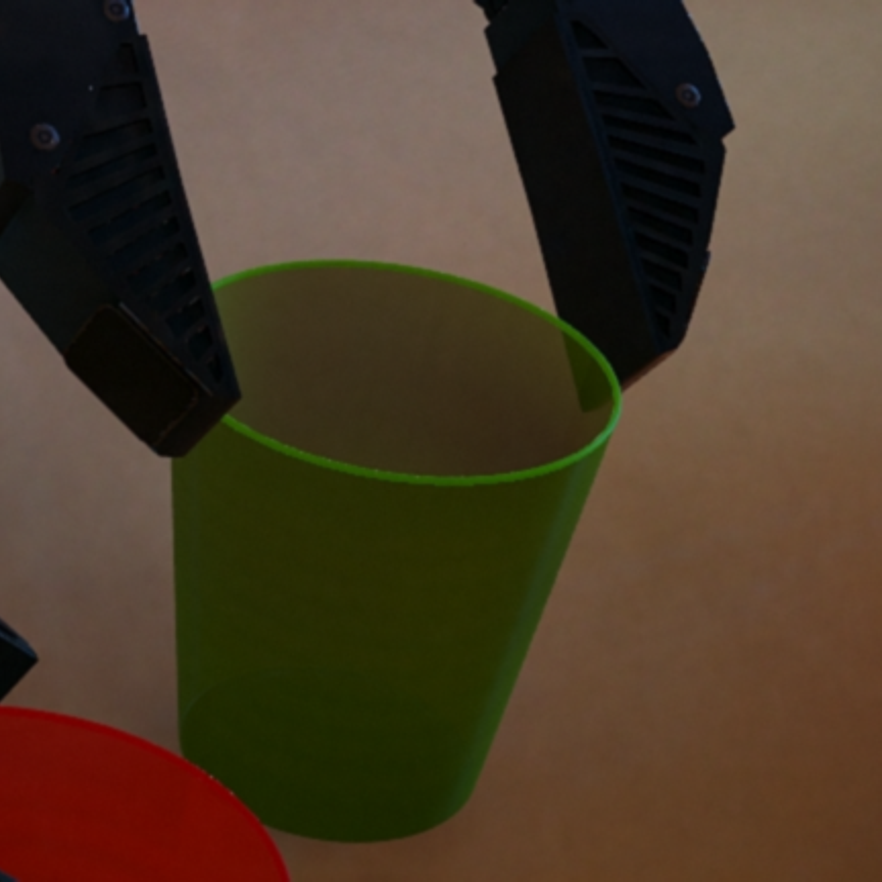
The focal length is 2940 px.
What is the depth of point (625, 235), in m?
0.49
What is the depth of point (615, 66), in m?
0.51
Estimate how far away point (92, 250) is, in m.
0.46
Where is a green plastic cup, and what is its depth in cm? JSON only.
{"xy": [358, 711], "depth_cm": 48.9}
